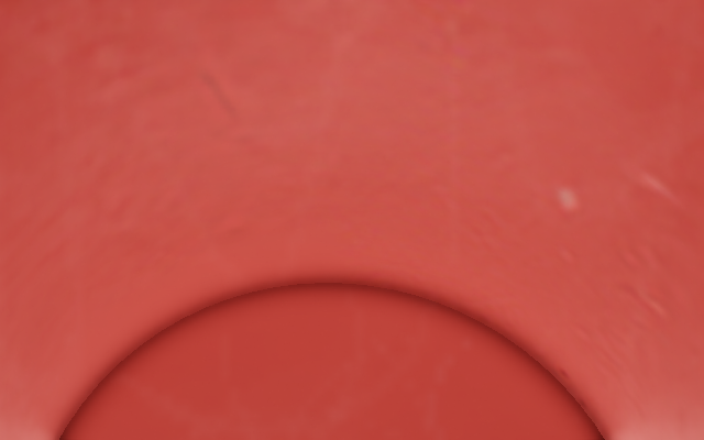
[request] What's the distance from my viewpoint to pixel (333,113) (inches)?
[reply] about 3.5 inches
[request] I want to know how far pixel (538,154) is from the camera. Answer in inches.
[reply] about 3.4 inches
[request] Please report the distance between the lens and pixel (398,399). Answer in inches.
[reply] about 4.0 inches
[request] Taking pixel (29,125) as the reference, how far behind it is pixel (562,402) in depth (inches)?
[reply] about 1.3 inches
